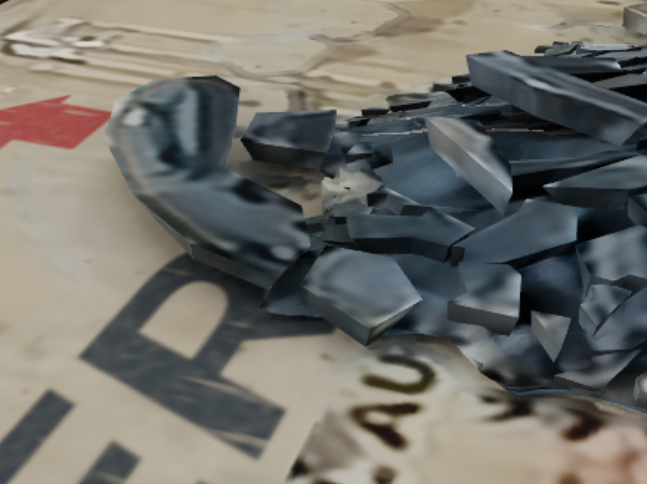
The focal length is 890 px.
- quick q: pixel [271, 354] under 320 mm from the cam?
= yes
- How far away from the viewer does pixel [144, 384] sit? Measure in millimetres. Number only.
= 137
- How far off is pixel [374, 273] from pixel [87, 194]? Measure in millimetres. Number only.
= 68
- I'd like the distance from the camera to pixel [489, 250]. Measure in millimetres. Number only.
= 142
- Which has the larger distance to the camera, pixel [87, 194] or pixel [550, 112]?
= pixel [87, 194]
- What distance is pixel [83, 478] from the camera at? Measure in millimetres. Number only.
= 122
- What depth would a depth sensor at the camera report for pixel [374, 273]? Measure in millimetres. Number only.
= 146
